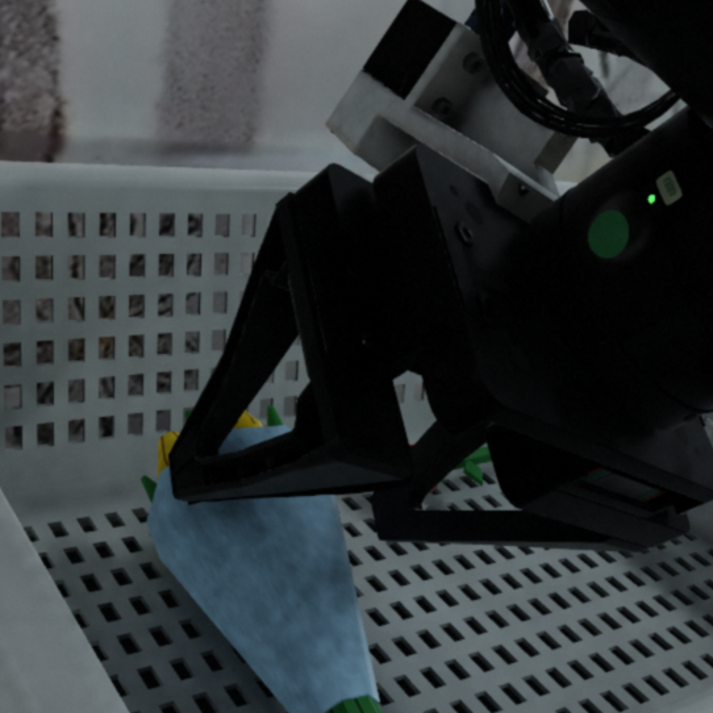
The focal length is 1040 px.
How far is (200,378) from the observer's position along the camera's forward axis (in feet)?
1.206

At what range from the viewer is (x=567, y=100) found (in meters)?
0.260

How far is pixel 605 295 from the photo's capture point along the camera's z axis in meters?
0.210

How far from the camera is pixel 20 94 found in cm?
35.5

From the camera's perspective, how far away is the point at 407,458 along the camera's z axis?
21.3 centimetres

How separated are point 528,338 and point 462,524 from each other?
0.317 feet

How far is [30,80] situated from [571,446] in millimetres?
239

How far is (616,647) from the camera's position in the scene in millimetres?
340

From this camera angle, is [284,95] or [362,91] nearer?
[362,91]

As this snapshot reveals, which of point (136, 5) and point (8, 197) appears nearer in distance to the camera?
point (8, 197)

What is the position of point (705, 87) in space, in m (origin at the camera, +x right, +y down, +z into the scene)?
(0.054, -0.041, 0.161)

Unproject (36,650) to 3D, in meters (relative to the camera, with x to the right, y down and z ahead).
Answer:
(-0.041, 0.038, 0.134)

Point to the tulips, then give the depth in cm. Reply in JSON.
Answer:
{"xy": [267, 558], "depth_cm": 26.9}

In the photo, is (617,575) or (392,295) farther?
(617,575)

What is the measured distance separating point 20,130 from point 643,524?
0.246 meters

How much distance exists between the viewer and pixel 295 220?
22.8cm

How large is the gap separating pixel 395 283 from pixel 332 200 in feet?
0.075

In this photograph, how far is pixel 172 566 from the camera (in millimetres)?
288
